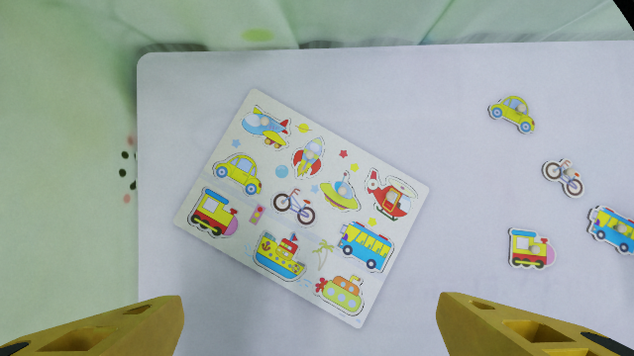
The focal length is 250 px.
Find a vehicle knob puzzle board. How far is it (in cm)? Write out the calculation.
Pixel: (294, 223)
Edges: (212, 154), (395, 259)
Apparent size = sqrt((395 - 212)^2 + (259 - 154)^2) = 211 px
True size: about 29.8 cm
Depth = focal length * true size / apparent size = 250 * 29.8 / 211 = 35.3 cm
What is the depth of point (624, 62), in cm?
40.0
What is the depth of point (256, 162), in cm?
36.1
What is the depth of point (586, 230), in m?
0.373
